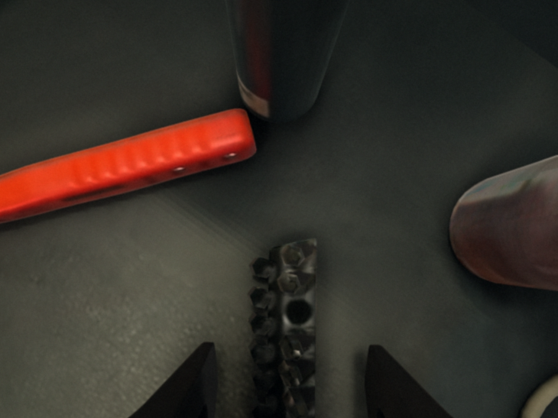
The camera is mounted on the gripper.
Input: Relative to the TCP, is the red tester screwdriver near (6, 199) off to the right? Answer yes or no.
Output: no
Input: Relative to the TCP, is the point at (252, 322) off to the right? Answer yes or no.
Output: no
Input: Relative to the TCP, is the point at (549, 396) off to the right? Answer yes or no.
Output: yes
Input: Find the left/right offset of the point at (263, 54) relative to the tips of the gripper. Use a full sentence.
Output: The horizontal offset in the image from the tool tip to the point at (263, 54) is 0.3 inches left.
Input: To have my jaws aim straight at the red tester screwdriver near (6, 199), which way in my camera view: up or down? Use a full sentence.
Output: In the wrist camera image, pointing straight at the red tester screwdriver near (6, 199) requires the gripper to move up.
Input: For this image, determine the depth of the point at (263, 54). Use a full sentence.
Output: From the viewpoint of this photo, the point at (263, 54) is 3.5 inches away.
Input: What forward distance along the tool axis separates the fingertips from the red tester screwdriver near (6, 199)? Use a full sentence.
Output: The axial distance from the jaws to the red tester screwdriver near (6, 199) is 0.9 inches.
